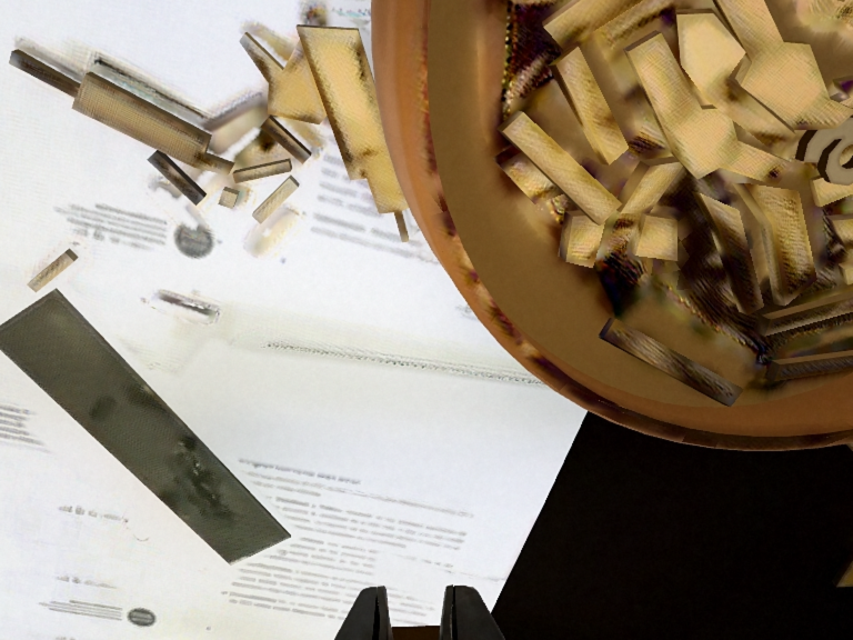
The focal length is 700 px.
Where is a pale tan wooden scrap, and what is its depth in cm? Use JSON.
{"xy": [773, 71], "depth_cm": 12.6}
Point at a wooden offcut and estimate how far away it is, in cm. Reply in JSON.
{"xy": [177, 139], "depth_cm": 15.1}
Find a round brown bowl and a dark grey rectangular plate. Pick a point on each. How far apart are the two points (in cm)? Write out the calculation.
Round brown bowl: at (761, 430), depth ≈ 14.5 cm
Dark grey rectangular plate: at (200, 499), depth ≈ 20.4 cm
Offset in the image plane ≈ 13.9 cm
Depth offset = 20.4 − 14.5 = 5.9 cm
Straight-line distance = √(offset in the image plane² + depth offset²) = √(13.9² + 5.9²) = 15.1 cm
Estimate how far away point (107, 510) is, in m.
0.207
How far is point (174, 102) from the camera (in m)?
0.150
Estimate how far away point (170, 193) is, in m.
0.160
